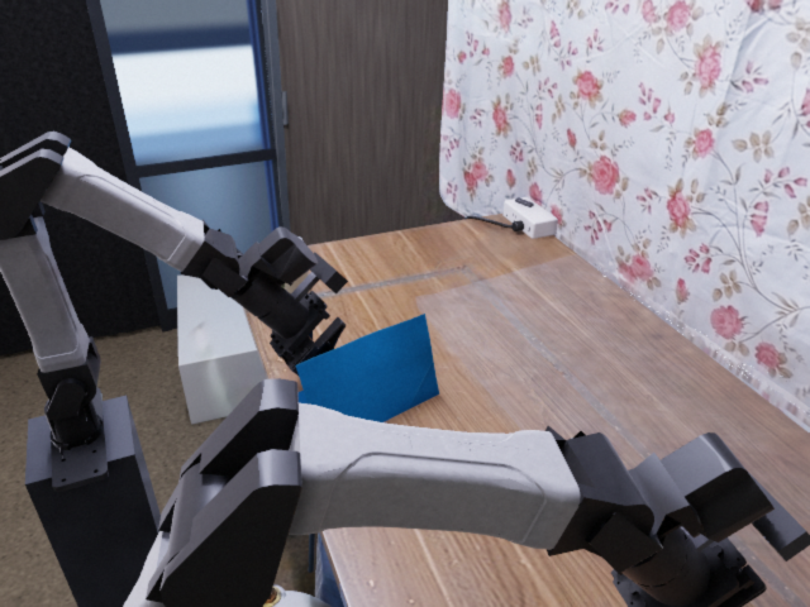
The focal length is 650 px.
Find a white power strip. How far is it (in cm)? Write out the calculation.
Pixel: (532, 221)
Endpoints: (506, 201), (554, 235)
Apparent span = √((554 - 506)² + (235 - 201)²) = 59 px
Real span ≈ 14.7 cm
Distance = focal length × real span / apparent span = 650 × 14.7 / 59 = 161.9 cm
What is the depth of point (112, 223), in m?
0.79
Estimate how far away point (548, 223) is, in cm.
150.1
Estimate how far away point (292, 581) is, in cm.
171.6
